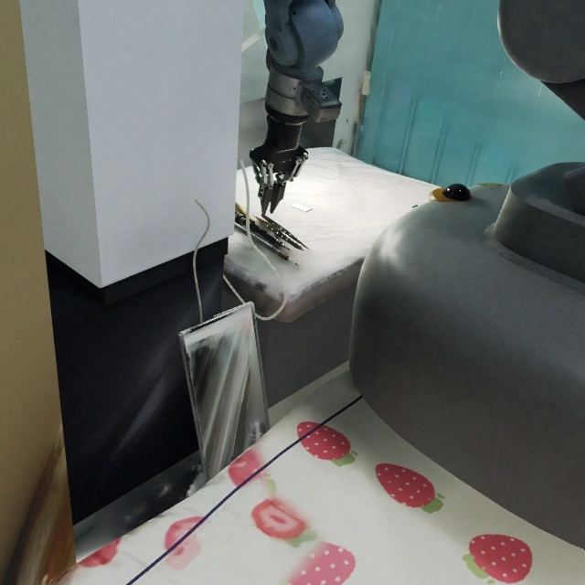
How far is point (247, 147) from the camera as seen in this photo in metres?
1.337

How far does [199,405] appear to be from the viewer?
827 millimetres

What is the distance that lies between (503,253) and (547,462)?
25.5cm

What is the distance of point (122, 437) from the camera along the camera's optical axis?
2.682 ft

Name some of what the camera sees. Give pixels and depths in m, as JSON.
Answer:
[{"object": "mirror", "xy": [210, 359], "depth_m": 0.833}]

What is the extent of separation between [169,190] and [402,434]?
0.396 m

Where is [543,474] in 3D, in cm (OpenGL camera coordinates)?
(25.4, -18.4, -65.6)

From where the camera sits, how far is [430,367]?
0.712 meters

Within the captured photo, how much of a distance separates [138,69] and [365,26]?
3.993 feet

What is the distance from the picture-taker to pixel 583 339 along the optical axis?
651 millimetres

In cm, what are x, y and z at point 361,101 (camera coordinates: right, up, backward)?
(19.1, 52.9, -179.1)

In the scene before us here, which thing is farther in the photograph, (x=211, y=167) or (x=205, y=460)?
(x=205, y=460)

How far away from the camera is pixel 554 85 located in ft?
2.297

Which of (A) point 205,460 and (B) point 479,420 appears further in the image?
(A) point 205,460

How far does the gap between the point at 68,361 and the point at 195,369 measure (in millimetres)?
165

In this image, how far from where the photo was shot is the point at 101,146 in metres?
0.602

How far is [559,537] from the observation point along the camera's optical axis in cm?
67.9

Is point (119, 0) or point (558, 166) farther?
point (558, 166)
